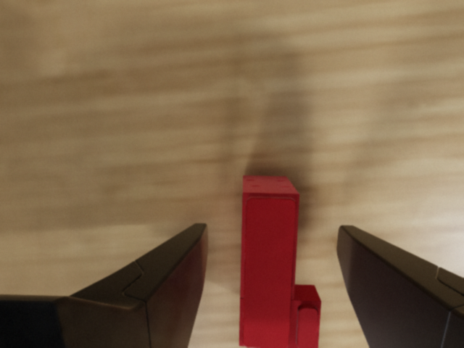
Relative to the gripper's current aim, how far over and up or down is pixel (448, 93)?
2.4 inches to the right; 1.8 inches up
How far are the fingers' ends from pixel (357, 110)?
2.1 inches
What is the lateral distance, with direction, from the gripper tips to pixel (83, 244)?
2.8 inches to the left
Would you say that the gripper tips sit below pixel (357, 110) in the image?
yes
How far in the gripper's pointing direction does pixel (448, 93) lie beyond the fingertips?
0.8 inches
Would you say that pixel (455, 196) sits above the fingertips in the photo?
yes
